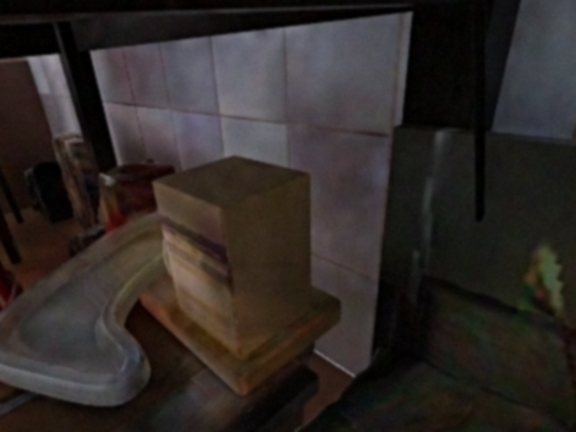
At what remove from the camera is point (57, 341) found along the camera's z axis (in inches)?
18.38

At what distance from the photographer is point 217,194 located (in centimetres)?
37.0

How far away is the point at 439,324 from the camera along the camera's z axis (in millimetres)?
453

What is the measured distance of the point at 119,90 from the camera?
43.82 inches

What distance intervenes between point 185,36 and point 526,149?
1.955 feet

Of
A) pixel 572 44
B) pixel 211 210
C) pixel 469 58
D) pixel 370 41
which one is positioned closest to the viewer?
pixel 211 210

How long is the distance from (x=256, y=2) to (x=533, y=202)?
11.59 inches

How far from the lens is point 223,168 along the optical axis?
1.474ft

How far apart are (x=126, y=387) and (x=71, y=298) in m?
0.236

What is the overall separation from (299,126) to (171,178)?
1.041 feet

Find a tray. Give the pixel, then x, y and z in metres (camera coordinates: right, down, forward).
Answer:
[36, 333], at (-0.361, 0.168, 0.486)

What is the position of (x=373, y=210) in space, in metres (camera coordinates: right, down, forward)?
(0.132, -0.006, 0.626)

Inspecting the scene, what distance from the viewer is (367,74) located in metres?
0.560

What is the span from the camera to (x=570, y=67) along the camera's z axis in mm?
414

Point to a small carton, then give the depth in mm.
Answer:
[234, 221], 353 mm

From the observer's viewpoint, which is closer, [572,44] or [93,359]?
[572,44]

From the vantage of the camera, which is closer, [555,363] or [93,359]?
[555,363]

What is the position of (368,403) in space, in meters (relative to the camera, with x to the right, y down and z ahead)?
(0.091, 0.222, 0.435)

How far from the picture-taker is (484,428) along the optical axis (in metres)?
0.391
